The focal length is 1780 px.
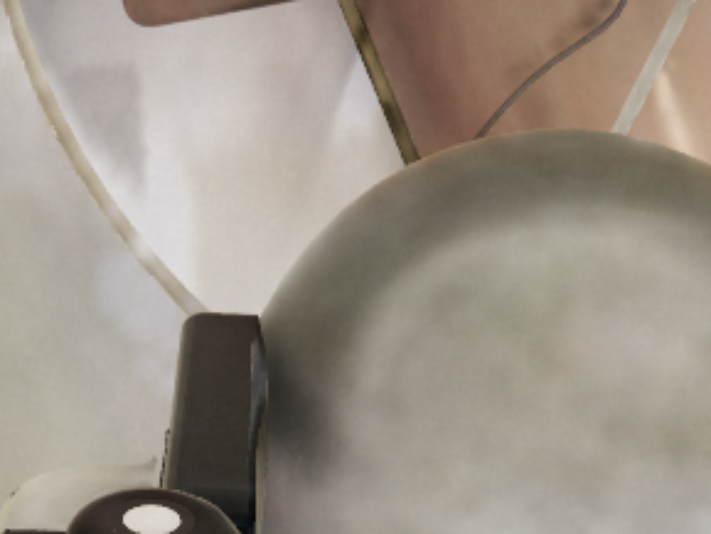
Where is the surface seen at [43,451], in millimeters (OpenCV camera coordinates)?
(-50, 30, 285)

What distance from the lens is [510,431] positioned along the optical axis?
13.8 cm

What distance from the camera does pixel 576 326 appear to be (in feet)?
0.459

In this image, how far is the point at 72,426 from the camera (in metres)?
0.300

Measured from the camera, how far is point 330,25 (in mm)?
1187

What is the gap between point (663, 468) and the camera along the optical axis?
0.452 ft

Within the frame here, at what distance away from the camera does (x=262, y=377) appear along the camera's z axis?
0.488ft

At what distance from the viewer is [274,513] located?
0.494ft

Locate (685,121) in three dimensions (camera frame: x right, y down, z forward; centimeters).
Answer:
(22.3, -9.8, 122.9)

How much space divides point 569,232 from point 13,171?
0.661 ft

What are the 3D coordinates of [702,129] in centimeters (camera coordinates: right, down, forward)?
(23.5, -9.3, 123.0)

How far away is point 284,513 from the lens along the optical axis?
0.489ft

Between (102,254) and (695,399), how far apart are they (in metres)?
0.231

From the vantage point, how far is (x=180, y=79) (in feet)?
3.019
